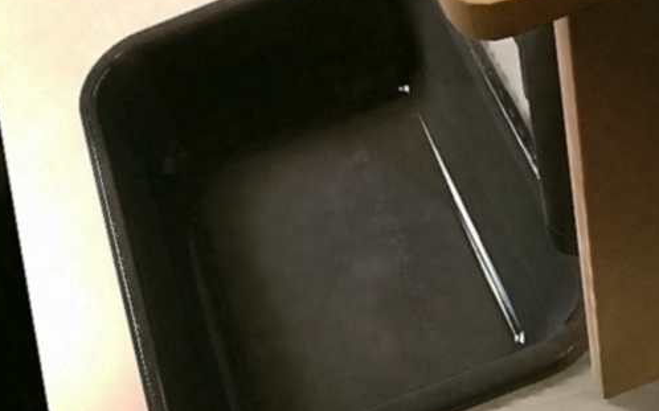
Q1. Compared with point (588, 214), is point (118, 186) closer to the camera? Yes or no?
A1. No.

Q2. Roughly how far is point (118, 186) from point (39, 267) in the actual scene?
A2. ~49mm.

Q3. How distant is point (588, 214) from point (134, 336)?
A3. ~218mm.

Q4. I need to know: is point (371, 75) nearer the camera than point (134, 336) is? Yes or no?
A4. No.

Q5. hey which is further back, point (617, 192) or point (39, 267)
A5. Point (39, 267).

Q6. Tell me the distance between the camera and point (179, 216).
A6. ~588mm.

